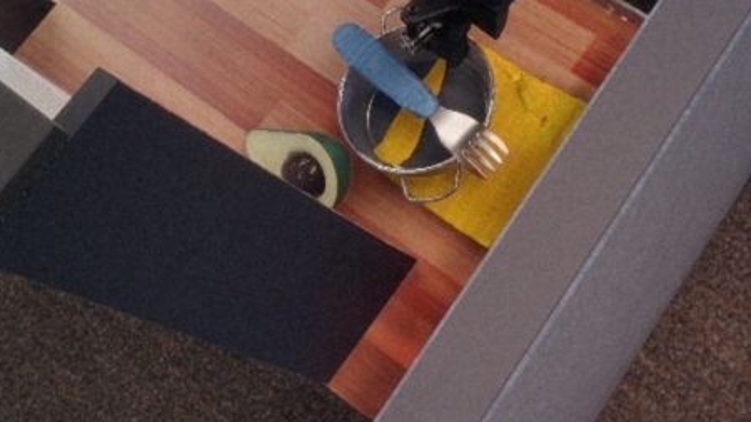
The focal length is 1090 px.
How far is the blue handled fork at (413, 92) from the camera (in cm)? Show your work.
Actual size ≈ 11.1 cm
Opposite edges: (338, 26), (471, 143)
Size in pixels = √((471 - 338)² + (143 - 26)²) = 177 px
Depth = focal length · actual size / size in pixels = 1090 · 11.1 / 177 = 68.4 cm
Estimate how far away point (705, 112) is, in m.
0.46
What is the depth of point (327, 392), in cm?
117.8
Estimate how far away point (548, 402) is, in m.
0.55
